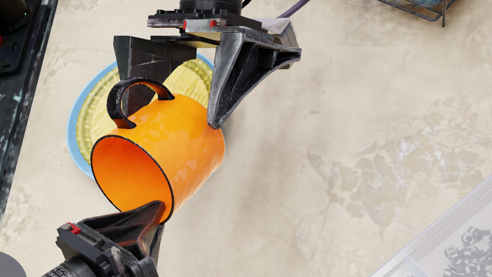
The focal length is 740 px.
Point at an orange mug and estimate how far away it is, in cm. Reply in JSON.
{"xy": [159, 163], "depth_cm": 58.4}
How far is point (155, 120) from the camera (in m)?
0.612
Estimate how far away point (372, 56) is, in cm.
82.7
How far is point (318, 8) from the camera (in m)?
0.896
